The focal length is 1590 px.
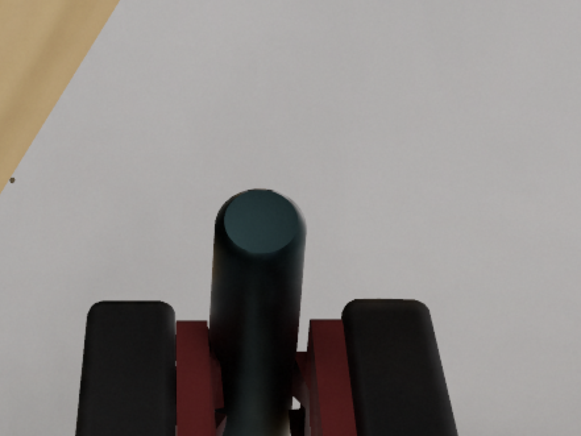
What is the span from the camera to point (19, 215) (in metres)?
0.40

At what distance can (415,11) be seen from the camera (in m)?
0.37

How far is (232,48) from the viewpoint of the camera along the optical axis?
1.272 feet

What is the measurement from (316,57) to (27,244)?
8.7 centimetres

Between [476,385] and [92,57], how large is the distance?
130mm

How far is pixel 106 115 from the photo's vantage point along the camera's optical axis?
39.6 cm

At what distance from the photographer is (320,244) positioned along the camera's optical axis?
368 mm

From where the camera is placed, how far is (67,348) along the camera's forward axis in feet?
1.26

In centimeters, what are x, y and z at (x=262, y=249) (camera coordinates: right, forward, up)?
(-0.1, 8.5, -0.2)

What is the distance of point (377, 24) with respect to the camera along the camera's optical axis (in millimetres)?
375

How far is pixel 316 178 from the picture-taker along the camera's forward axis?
1.219 ft

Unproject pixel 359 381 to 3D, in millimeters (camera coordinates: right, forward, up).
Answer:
(4, 94, -10)

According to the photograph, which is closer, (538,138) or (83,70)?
(538,138)

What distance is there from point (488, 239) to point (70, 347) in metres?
0.10

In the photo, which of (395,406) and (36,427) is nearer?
(395,406)

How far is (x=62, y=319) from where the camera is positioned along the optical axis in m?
0.39

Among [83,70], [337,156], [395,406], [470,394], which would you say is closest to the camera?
[395,406]

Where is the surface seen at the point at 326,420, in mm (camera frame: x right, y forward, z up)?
(2, 92, -12)

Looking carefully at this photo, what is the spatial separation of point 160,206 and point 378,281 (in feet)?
0.19

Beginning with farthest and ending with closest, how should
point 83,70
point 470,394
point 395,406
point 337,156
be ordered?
point 83,70
point 337,156
point 470,394
point 395,406

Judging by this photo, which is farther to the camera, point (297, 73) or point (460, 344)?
point (297, 73)

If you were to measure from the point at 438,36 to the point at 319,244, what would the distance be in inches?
2.17

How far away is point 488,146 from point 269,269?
277 millimetres
